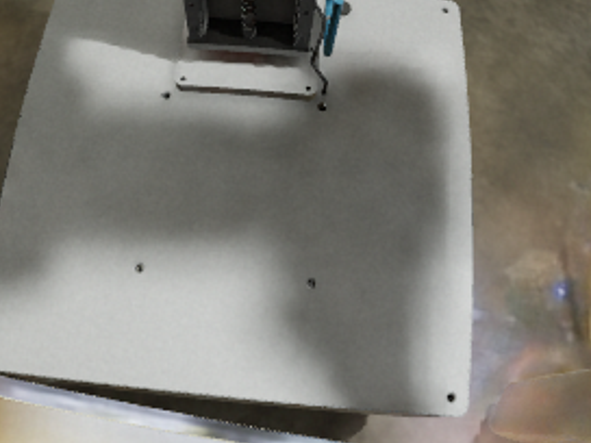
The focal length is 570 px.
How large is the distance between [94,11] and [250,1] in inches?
10.38

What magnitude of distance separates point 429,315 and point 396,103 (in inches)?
10.42

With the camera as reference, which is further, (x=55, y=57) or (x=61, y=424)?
(x=55, y=57)

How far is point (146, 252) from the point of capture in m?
0.607

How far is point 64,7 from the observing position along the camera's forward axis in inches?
28.16

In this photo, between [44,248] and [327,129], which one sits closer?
[44,248]

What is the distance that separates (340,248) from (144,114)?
0.281 metres

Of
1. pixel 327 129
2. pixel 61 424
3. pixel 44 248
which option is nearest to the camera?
pixel 61 424

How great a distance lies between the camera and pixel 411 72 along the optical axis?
715 millimetres

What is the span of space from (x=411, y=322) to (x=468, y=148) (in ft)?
0.763

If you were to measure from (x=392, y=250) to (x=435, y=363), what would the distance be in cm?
13.3

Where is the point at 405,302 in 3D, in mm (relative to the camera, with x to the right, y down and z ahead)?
(120, 87, 613)

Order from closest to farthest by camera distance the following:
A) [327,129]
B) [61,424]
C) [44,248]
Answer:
[61,424]
[44,248]
[327,129]

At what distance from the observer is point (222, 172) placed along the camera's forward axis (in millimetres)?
645

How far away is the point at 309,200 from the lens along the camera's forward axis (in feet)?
2.108

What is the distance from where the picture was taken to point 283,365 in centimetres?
57.9

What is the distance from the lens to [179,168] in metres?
0.643

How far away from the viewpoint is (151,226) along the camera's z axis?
2.025ft

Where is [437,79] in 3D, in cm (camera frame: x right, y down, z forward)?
(18.4, -18.8, 71.6)

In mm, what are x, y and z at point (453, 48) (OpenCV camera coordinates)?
(212, -238, 736)

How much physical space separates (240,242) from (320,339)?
137 millimetres

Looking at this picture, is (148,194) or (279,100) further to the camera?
(279,100)

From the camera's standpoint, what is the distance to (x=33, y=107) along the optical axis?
659 mm
